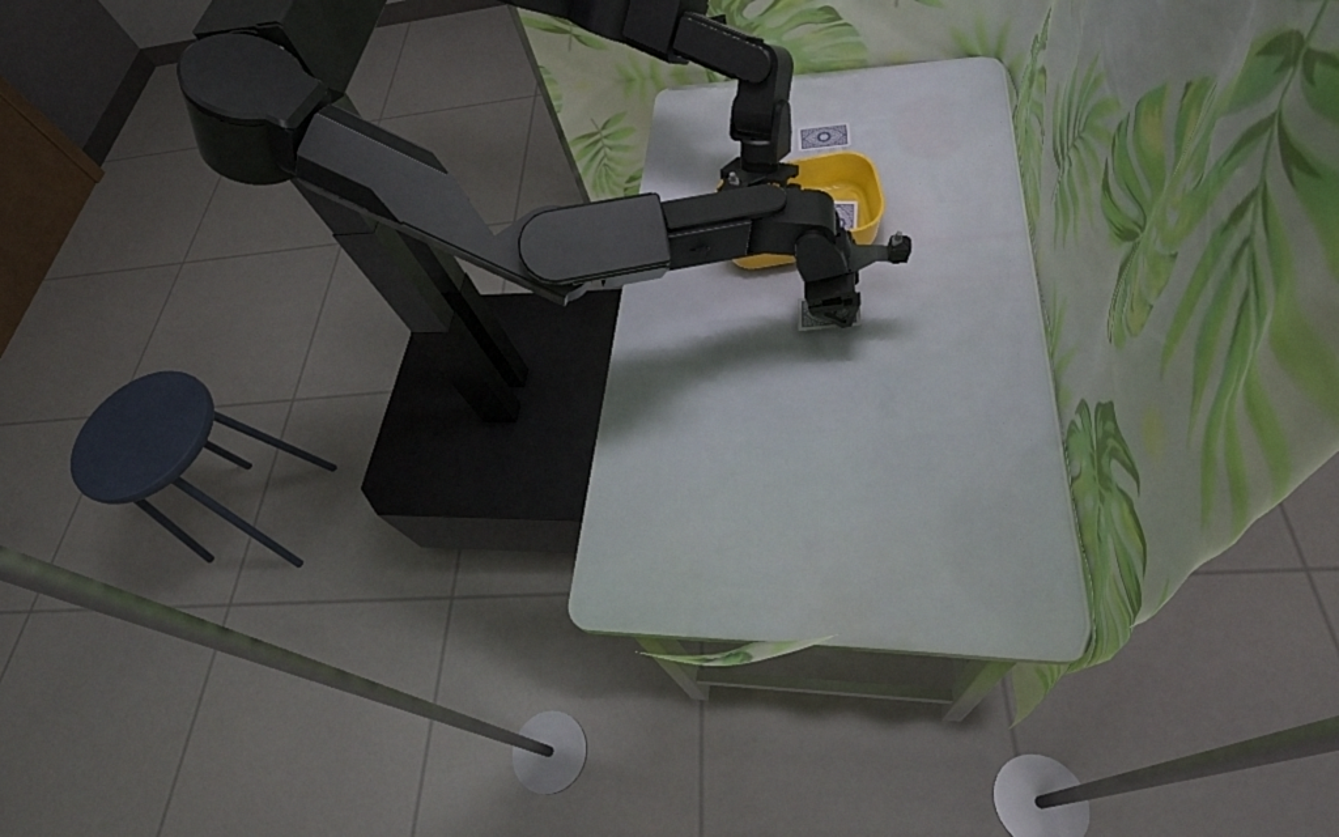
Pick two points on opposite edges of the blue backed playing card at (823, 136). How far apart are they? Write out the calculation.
Physical size ≈ 8.6 cm
Edges: (797, 139), (849, 134)
Size in pixels = √((849 - 797)² + (139 - 134)²) = 52 px
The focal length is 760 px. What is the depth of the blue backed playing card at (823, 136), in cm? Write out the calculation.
Depth = focal length · physical size / size in pixels = 760 · 8.6 / 52 = 125.7 cm
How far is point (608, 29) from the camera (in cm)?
109.3
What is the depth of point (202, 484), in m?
2.113
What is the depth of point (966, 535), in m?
0.908
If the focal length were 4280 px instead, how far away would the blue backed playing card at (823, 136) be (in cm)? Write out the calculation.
Depth = focal length · physical size / size in pixels = 4280 · 8.6 / 52 = 707.8 cm
